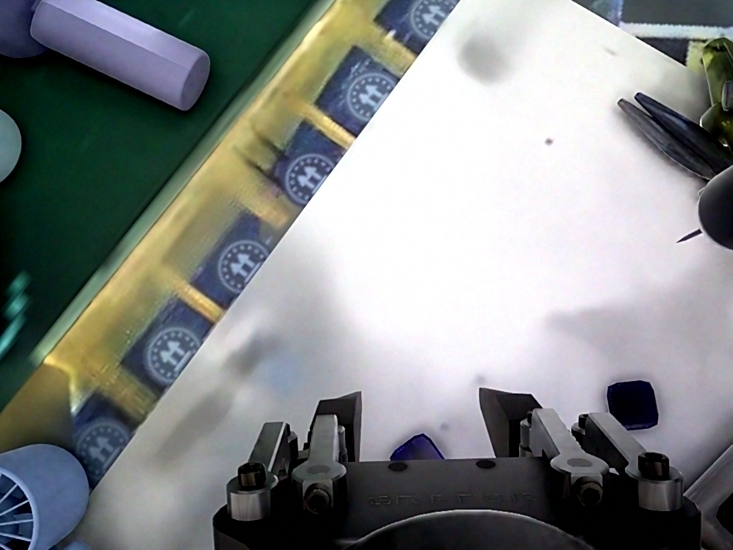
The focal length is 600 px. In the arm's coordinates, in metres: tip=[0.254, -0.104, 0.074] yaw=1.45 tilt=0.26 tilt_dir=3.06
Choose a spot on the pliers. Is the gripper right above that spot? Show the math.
Pliers: pixel (703, 145)
Going straight down, the gripper lands at: (414, 392)
Offset right in the image ≈ 0.158 m
Offset up in the image ≈ 0.125 m
Image right, in the arm's axes = (cos(yaw), sin(yaw)) = (cos(1.45), sin(1.45)) = (0.121, 0.993)
Image up, in the arm's axes = (-sin(yaw), cos(yaw)) = (-0.993, 0.121)
Move = offset right · image right + offset up · image up = 0.158 · (0.121, 0.993) + 0.125 · (-0.993, 0.121) = (-0.105, 0.172) m
New position = tip + move = (0.254, -0.104) + (-0.105, 0.172) = (0.149, 0.068) m
Length of the move = √((-0.105)² + 0.172²) = 0.202 m
Lined up (within 0.02 m)? 0.202 ≥ 0.02, so no
